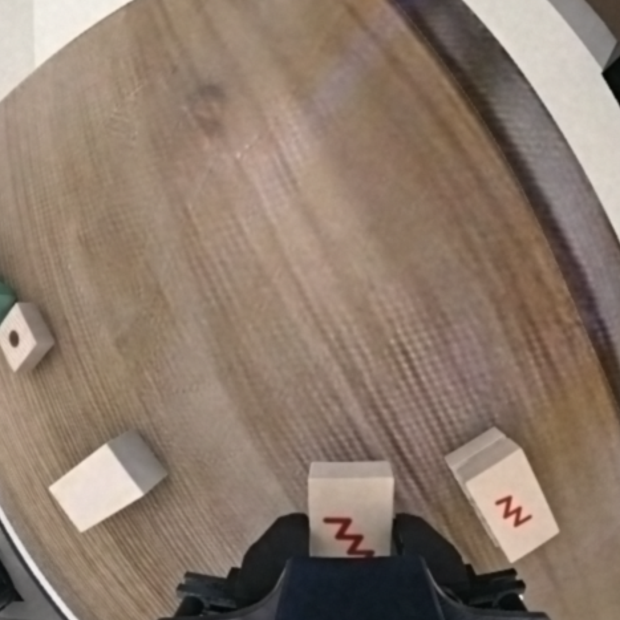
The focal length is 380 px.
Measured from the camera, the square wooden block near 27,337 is 17.7 centimeters away.
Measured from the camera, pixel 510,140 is 17.0 centimeters away.
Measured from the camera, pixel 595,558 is 16.4 centimeters away.
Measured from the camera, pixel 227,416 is 18.3 centimeters away.
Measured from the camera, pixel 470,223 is 17.0 centimeters away.
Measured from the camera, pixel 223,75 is 18.1 centimeters away.
